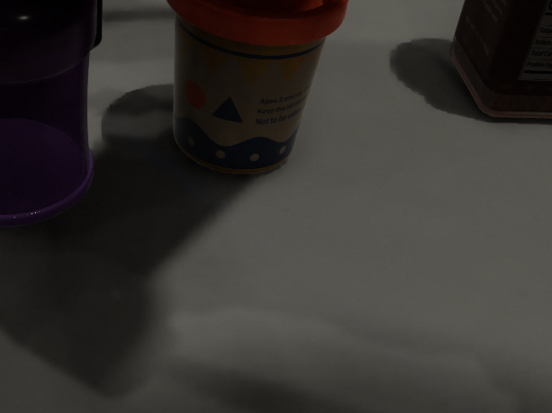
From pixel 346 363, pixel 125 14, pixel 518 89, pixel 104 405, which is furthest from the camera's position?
pixel 125 14

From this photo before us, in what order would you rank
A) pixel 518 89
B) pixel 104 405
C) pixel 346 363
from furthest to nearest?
pixel 518 89 → pixel 346 363 → pixel 104 405

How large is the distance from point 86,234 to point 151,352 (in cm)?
4.4

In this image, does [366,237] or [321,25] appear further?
[366,237]

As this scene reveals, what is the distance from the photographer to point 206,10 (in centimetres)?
24.4

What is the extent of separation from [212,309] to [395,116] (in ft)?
0.368

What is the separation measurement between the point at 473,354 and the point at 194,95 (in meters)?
0.103

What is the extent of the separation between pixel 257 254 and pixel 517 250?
0.076m

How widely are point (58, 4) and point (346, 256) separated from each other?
102 millimetres

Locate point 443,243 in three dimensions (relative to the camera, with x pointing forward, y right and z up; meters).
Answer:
(0.274, 0.048, -0.010)

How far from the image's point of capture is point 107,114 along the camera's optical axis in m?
0.297

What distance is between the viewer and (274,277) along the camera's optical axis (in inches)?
9.95

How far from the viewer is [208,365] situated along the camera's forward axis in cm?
22.7

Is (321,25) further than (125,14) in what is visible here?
No

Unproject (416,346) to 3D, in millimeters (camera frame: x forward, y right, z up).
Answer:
(241, 35, -35)

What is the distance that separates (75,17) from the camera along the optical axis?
0.217 m

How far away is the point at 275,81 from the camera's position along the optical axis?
10.25 inches

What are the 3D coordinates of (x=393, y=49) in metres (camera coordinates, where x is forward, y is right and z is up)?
(0.355, 0.043, 0.058)

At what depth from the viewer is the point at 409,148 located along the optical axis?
0.308 meters

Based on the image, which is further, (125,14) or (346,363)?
(125,14)

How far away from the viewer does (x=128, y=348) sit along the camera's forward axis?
0.227 metres

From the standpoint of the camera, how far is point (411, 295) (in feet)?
0.838

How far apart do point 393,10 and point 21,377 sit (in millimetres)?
225
